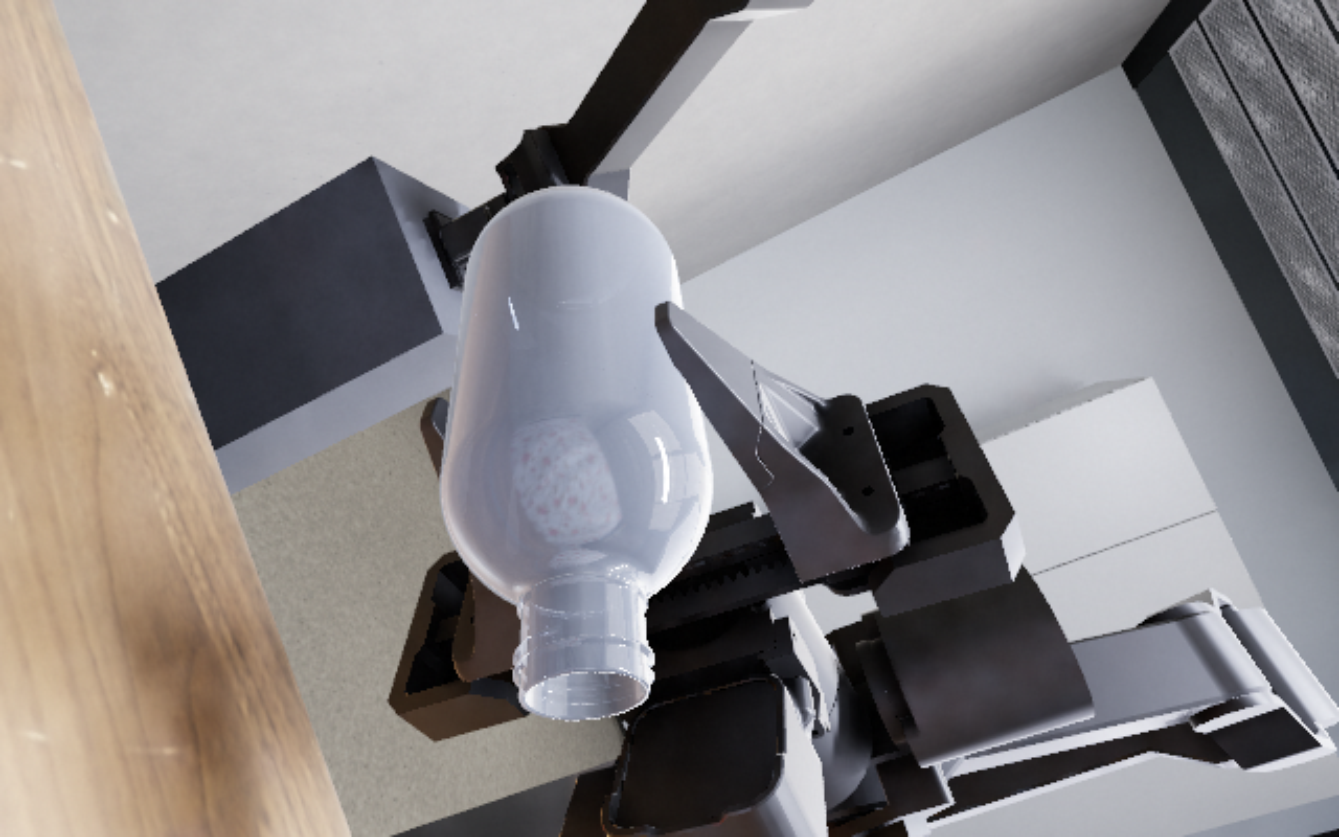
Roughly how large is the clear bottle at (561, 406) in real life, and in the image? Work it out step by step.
Real size ≈ 12.9 cm
Edge pixels: (524, 196), (616, 713)
Size in pixels = √((616 − 524)² + (713 − 196)²) = 525 px
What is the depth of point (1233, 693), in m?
0.32
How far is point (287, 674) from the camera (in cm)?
27.6
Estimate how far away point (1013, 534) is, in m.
0.18
